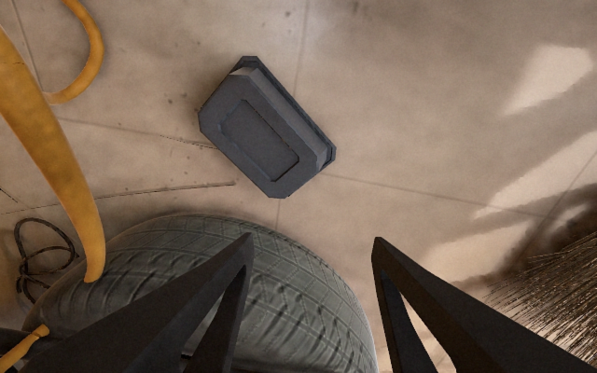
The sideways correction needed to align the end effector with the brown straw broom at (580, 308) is 14.2 inches to the right.
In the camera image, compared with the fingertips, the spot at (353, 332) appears lower.
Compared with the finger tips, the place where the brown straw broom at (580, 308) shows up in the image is lower.
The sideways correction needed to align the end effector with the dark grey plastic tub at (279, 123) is 1.6 inches to the left.
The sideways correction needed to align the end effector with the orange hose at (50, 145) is 4.6 inches to the left.
